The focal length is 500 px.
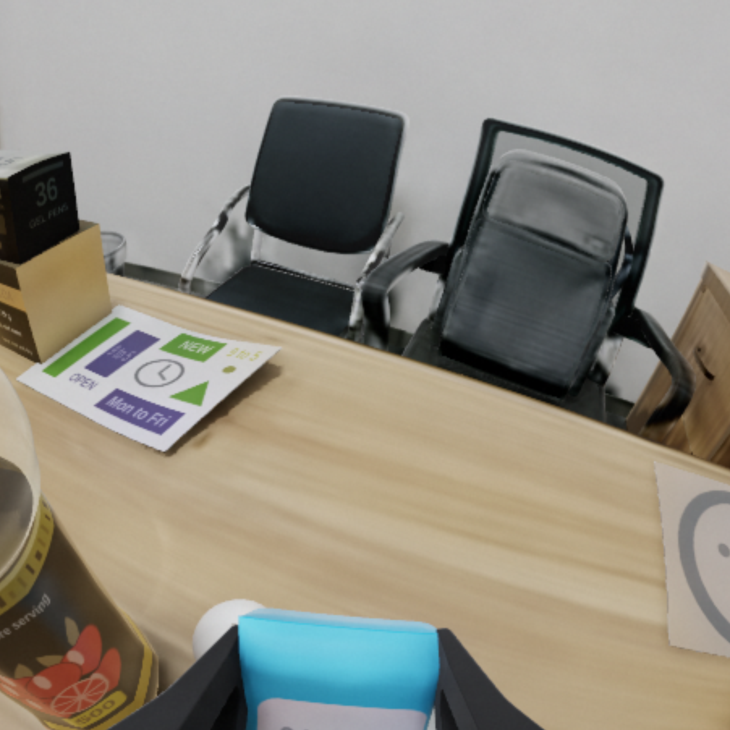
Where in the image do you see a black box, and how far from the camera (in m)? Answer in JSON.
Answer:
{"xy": [23, 209], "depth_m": 0.309}

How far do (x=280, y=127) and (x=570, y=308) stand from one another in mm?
908

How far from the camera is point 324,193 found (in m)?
1.29

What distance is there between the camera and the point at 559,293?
0.91m

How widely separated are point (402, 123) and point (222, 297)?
65.8 cm

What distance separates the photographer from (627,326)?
990 millimetres

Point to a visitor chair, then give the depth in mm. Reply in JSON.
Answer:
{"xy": [343, 144], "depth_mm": 1242}

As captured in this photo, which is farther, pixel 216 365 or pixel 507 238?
pixel 507 238

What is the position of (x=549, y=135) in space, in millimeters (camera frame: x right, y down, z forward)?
(413, -526, 989)

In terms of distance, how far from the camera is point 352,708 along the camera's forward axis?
95 millimetres

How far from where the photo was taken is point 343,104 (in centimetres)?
121.6

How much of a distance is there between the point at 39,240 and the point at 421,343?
0.85m

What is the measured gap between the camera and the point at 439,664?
0.313 ft

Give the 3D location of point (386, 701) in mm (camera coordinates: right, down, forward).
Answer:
(5, 77, 95)

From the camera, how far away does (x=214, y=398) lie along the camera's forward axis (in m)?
0.36

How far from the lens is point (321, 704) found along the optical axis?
9.5 cm

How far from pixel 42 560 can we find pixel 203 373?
0.916 ft

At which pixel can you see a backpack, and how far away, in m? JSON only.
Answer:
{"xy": [539, 224], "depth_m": 0.902}

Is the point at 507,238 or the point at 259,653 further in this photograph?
the point at 507,238

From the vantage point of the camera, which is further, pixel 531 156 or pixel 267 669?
pixel 531 156
